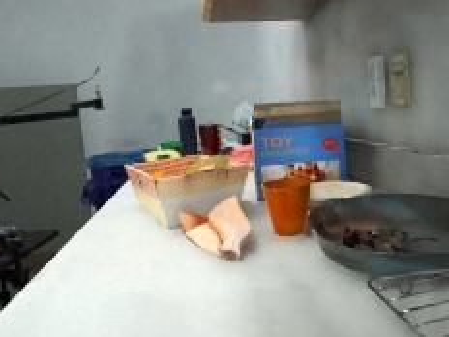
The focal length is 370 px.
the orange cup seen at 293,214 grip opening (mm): 63
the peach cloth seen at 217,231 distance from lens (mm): 583
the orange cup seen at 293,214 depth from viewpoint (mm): 573
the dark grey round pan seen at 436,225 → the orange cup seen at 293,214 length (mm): 219
